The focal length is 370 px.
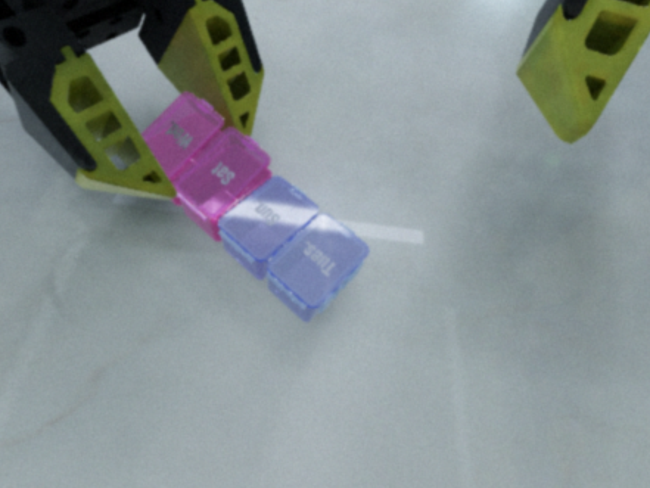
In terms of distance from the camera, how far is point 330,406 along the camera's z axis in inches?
5.99

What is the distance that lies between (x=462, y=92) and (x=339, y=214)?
0.139m

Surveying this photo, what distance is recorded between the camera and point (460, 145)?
0.776ft

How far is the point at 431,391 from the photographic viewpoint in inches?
6.37

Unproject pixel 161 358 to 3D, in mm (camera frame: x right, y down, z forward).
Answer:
(-69, 48, 150)

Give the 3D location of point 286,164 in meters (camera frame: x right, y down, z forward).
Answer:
(-0.023, -0.045, 0.208)

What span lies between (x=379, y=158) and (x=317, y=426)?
14.8 centimetres

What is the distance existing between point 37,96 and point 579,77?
0.171 metres

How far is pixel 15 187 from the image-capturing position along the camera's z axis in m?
0.175

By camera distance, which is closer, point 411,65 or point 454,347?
point 454,347

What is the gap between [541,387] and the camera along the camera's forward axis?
171mm

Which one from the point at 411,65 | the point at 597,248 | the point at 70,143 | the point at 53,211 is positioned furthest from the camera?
the point at 411,65

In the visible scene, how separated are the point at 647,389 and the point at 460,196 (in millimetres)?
122

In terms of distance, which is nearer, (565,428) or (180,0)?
(180,0)

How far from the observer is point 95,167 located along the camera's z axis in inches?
5.13

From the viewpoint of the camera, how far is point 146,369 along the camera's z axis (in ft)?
0.481

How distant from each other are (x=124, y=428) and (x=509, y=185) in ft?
0.755

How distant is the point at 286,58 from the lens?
25.3cm

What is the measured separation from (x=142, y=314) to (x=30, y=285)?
52mm

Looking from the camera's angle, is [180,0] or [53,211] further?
[53,211]

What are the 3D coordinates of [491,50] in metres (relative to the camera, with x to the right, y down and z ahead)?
(0.125, -0.147, 0.291)

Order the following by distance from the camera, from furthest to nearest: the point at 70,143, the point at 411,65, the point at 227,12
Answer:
the point at 411,65 → the point at 227,12 → the point at 70,143

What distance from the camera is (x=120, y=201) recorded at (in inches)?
7.12
